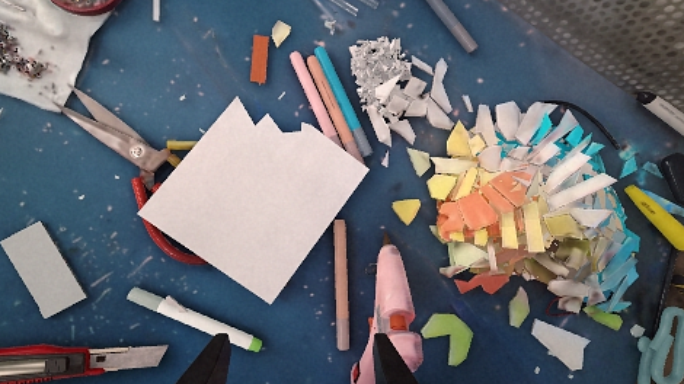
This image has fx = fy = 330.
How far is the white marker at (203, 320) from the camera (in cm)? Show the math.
Real span ≈ 12.3 cm
Opposite edges: (131, 290), (261, 345)
Span in pixels = √((261 - 131)² + (345 - 290)²) = 141 px
Depth = focal length · real span / span in pixels = 330 · 12.3 / 141 = 28.8 cm
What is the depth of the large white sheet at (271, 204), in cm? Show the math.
Real span ≈ 13.7 cm
Opposite edges: (193, 147), (318, 238)
Span in pixels = √((318 - 193)² + (238 - 147)²) = 155 px
Depth = focal length · real span / span in pixels = 330 · 13.7 / 155 = 29.2 cm
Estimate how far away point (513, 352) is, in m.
0.350
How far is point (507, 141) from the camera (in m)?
0.354
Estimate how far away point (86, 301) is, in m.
0.290
